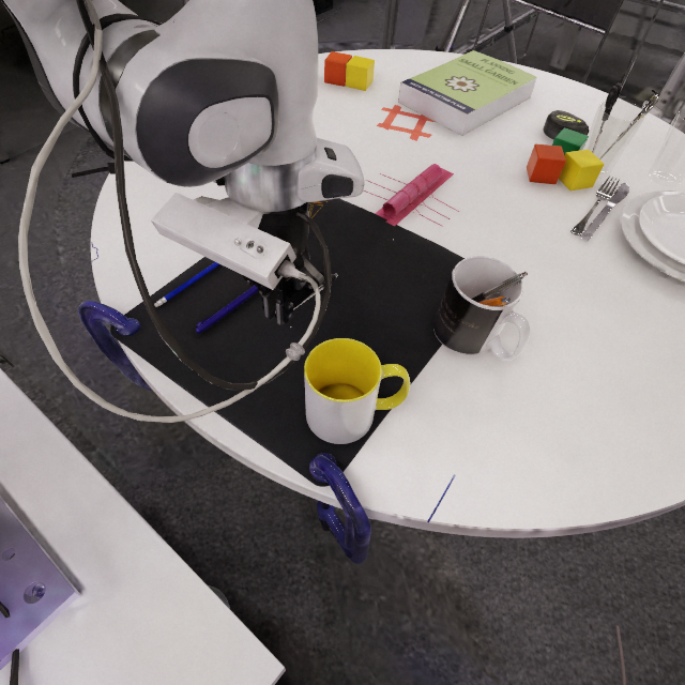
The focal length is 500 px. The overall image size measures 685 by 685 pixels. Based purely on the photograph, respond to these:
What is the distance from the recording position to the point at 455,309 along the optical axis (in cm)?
62.0

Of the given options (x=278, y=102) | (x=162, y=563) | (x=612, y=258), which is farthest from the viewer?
(x=612, y=258)

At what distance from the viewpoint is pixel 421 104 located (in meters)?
1.05

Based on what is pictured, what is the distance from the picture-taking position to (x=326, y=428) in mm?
554

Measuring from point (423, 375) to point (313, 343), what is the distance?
151mm

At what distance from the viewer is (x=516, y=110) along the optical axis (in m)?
1.10

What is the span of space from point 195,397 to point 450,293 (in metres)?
0.34

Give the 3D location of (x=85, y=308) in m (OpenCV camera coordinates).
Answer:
(-0.341, -0.045, 0.666)

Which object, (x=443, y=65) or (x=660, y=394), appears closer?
(x=660, y=394)

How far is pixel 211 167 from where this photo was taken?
35.8 centimetres

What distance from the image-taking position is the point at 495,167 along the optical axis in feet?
3.13

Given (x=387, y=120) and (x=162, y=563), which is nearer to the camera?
(x=162, y=563)

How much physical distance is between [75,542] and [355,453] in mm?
293

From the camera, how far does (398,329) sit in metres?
0.69

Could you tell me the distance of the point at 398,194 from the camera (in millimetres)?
840

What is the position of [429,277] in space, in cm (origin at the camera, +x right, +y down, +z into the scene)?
(13.1, -9.8, 75.8)

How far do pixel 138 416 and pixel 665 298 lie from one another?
0.76 meters
